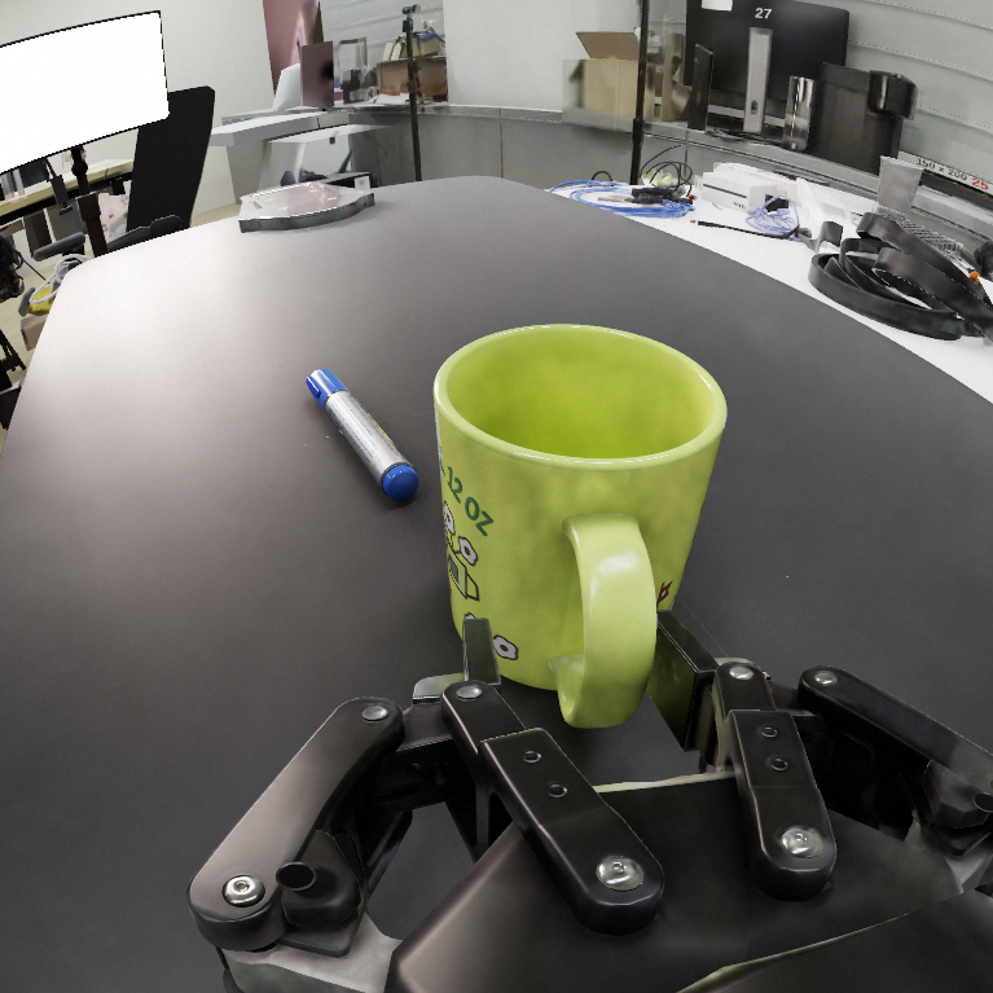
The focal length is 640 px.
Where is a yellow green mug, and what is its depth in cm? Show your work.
Pixel: (580, 429)
Endpoints: (505, 676), (600, 327)
Apparent size = √((600 − 505)² + (676 − 327)²) = 362 px
Physical size ≈ 12.4 cm
Distance = focal length × physical size ÷ apparent size = 640 × 12.4 ÷ 362 = 21.9 cm
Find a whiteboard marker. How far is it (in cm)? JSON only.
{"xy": [345, 408], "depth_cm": 32.7}
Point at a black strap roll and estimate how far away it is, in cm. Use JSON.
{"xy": [926, 273], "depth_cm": 48.1}
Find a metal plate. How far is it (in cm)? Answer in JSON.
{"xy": [288, 209], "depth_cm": 73.4}
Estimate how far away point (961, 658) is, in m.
0.208
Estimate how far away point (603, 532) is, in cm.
15.2
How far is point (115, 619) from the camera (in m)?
0.252
